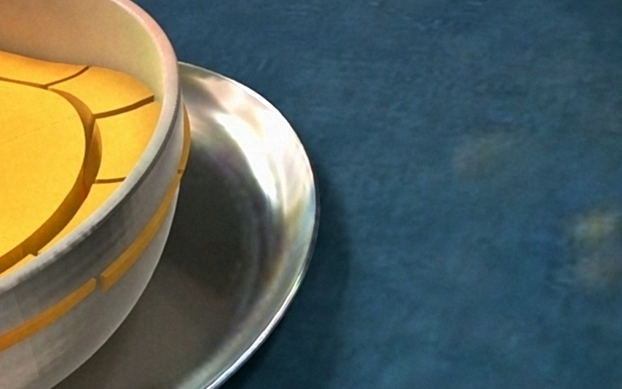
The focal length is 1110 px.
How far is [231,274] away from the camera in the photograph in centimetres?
25.4

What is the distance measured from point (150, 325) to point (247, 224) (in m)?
0.036

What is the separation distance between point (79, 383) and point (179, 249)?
4.2 centimetres

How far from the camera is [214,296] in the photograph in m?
0.250

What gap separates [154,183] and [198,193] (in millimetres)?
78

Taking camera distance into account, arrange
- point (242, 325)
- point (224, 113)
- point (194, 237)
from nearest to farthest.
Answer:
1. point (242, 325)
2. point (194, 237)
3. point (224, 113)

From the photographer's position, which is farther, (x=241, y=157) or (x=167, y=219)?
(x=241, y=157)

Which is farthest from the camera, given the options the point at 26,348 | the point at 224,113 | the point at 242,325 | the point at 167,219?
the point at 224,113

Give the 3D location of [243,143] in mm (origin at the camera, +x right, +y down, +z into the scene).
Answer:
(-17, -13, 285)

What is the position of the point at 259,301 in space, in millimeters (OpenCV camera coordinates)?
(-11, 23, 243)

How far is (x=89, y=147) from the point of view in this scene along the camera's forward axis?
23.6 cm

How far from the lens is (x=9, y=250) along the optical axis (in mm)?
201

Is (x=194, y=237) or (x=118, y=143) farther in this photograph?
(x=194, y=237)

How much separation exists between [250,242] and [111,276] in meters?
0.070

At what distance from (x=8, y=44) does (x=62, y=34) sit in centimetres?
1.6

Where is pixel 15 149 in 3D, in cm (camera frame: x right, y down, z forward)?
(-6.0, -0.9, 22.5)

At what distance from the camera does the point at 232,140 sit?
287 millimetres

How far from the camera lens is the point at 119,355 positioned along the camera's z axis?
9.42 inches

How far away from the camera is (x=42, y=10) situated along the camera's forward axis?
10.09 inches

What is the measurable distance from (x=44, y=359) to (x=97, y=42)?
0.085 meters

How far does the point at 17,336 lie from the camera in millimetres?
184

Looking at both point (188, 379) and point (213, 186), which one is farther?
point (213, 186)

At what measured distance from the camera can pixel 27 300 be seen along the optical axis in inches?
7.12
